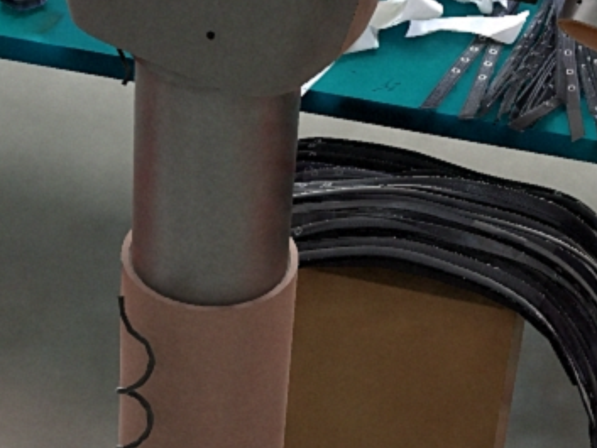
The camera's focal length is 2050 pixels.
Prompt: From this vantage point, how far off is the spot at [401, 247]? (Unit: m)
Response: approx. 2.36 m

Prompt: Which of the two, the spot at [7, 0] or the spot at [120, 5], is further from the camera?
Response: the spot at [7, 0]

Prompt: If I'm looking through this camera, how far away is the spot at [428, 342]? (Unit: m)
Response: approx. 2.45 m

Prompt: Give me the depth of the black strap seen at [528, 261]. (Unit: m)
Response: approx. 2.36 m

